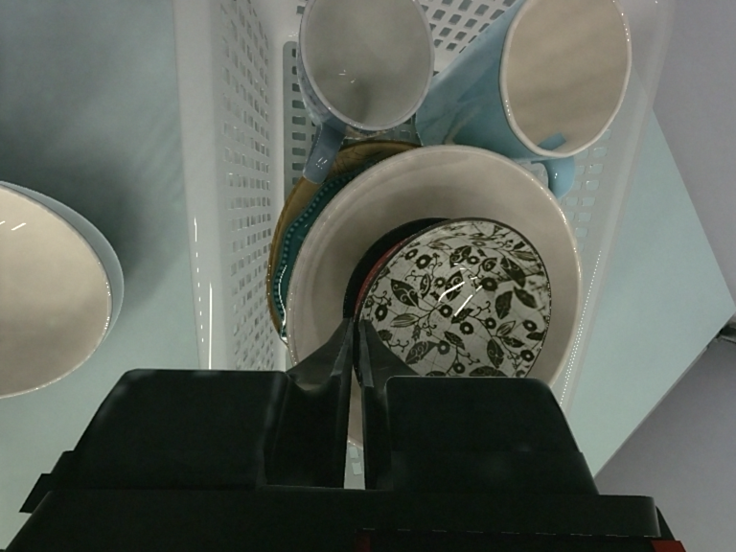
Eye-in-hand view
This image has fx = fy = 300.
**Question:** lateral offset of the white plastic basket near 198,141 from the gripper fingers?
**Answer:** It's 6.4 cm to the left.

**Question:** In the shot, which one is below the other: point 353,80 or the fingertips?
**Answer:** The fingertips appear below point 353,80 in the shot.

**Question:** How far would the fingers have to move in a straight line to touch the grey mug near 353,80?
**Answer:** 18.2 cm in a straight line.

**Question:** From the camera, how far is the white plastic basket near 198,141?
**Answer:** Around 12.5 cm.

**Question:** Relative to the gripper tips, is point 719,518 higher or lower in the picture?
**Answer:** Point 719,518 is lower in the picture.

